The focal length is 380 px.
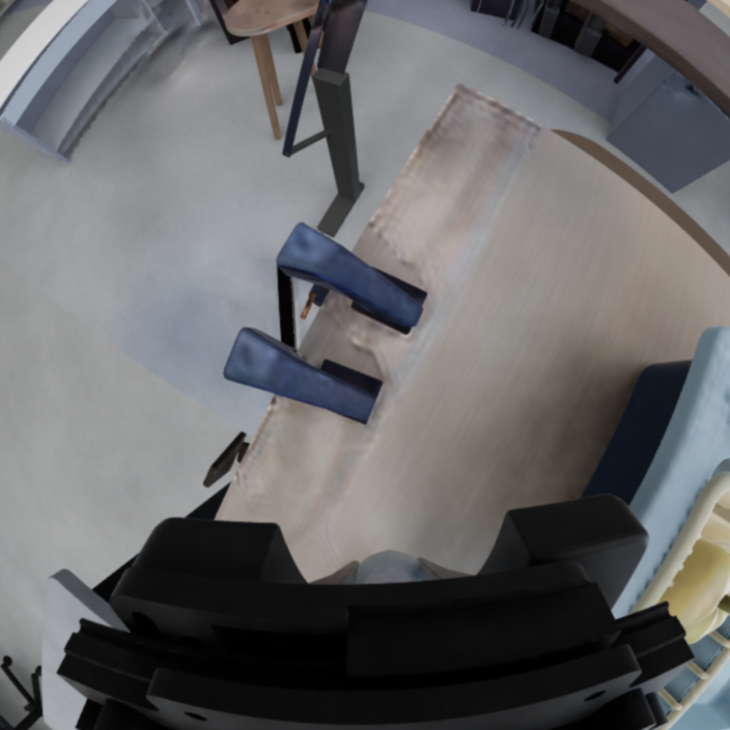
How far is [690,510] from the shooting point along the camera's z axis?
11.4 cm

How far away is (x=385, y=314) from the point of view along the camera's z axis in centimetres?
18.0

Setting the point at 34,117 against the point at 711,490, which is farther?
the point at 34,117

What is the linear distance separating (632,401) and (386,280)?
16.2 centimetres

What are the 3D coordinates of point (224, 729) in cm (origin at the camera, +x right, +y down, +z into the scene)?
(-1.5, 3.8, 2.5)

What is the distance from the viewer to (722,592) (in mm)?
91

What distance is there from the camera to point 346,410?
6.94 inches

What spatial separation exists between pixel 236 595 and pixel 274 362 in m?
0.127

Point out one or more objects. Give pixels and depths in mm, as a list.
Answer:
- blue clamp (328, 273): 158 mm

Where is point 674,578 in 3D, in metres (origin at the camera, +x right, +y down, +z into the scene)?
(0.140, 0.095, 0.112)

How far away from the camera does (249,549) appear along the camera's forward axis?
0.043 metres

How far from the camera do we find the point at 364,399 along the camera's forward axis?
0.180 metres

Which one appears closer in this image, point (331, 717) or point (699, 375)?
point (331, 717)

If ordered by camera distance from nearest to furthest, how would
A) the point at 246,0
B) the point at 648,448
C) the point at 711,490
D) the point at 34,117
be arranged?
1. the point at 711,490
2. the point at 648,448
3. the point at 246,0
4. the point at 34,117

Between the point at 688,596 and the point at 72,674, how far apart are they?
0.652 ft

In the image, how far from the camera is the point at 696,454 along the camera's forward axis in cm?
11.5

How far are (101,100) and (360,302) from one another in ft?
4.964

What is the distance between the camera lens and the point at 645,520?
0.380 feet
